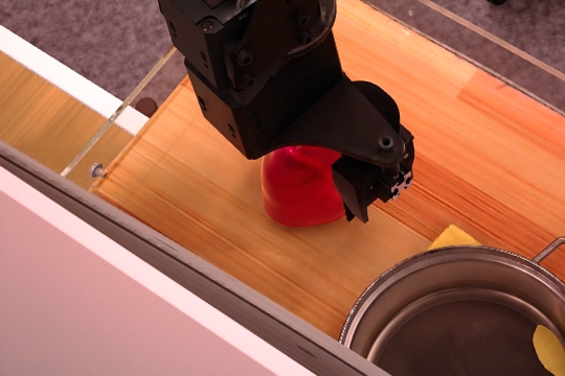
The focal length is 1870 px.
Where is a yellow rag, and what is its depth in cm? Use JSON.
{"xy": [554, 361], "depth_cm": 73.6}
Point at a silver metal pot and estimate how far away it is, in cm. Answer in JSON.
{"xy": [433, 297], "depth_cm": 75.3}
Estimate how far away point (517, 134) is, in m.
0.794
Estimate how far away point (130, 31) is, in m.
1.552
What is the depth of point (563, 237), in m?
0.733
